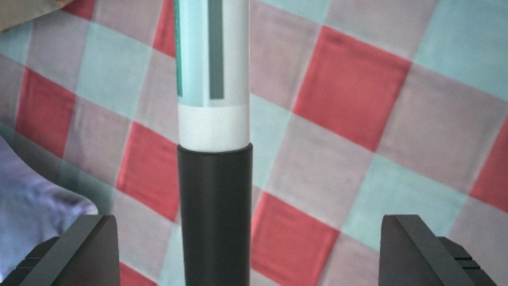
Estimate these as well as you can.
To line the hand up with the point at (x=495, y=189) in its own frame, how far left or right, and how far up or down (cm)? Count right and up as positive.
+9.5, -1.5
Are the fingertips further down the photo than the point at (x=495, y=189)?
yes
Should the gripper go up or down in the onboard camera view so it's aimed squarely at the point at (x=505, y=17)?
up
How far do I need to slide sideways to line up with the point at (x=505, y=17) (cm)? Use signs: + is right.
+9.3
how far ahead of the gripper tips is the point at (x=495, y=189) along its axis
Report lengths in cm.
9.8
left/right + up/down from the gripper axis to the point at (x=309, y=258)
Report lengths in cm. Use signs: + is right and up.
+2.7, -6.0
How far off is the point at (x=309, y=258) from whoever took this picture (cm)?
26.7
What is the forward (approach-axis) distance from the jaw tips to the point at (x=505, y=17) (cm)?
9.9
